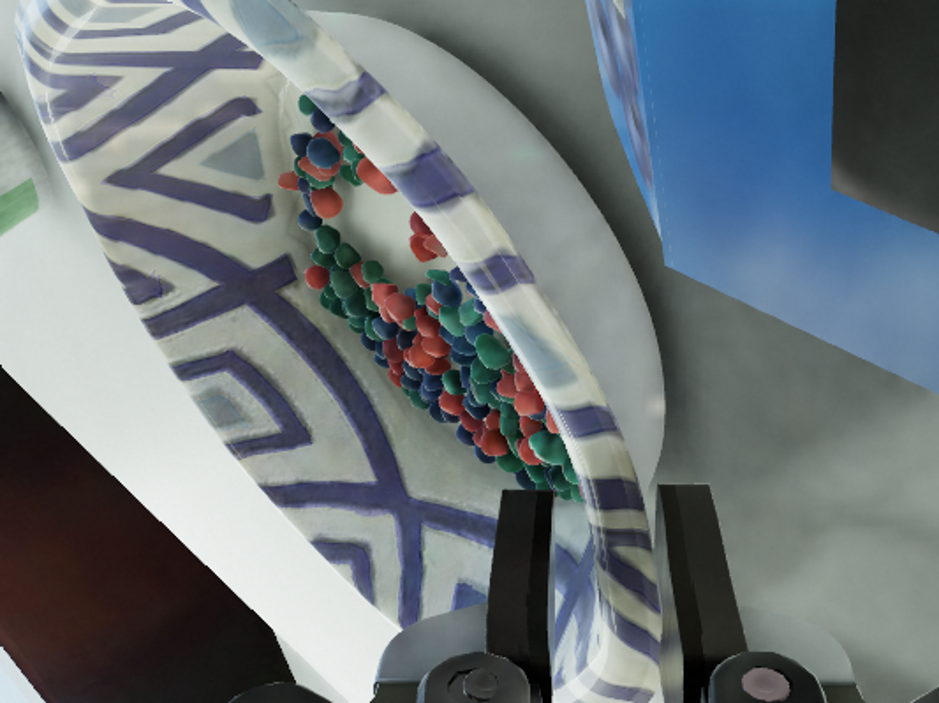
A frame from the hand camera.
For the next grasp on the stone near column 436, row 346, shift left or shift right? Tell me briefly. Going by the photo, left.
With a tolerance of 0.044 m, is the gripper pointed at the surface at column 83, row 127? Answer yes or no. No.
teleop check: sideways distance from claw to the surface at column 0, row 106? Roughly is fine. Tell me briefly. Something like 0.18 m left.
Is the gripper's aim off the surface at column 480, row 111 by no more than 0.03 m? Answer yes or no. No.
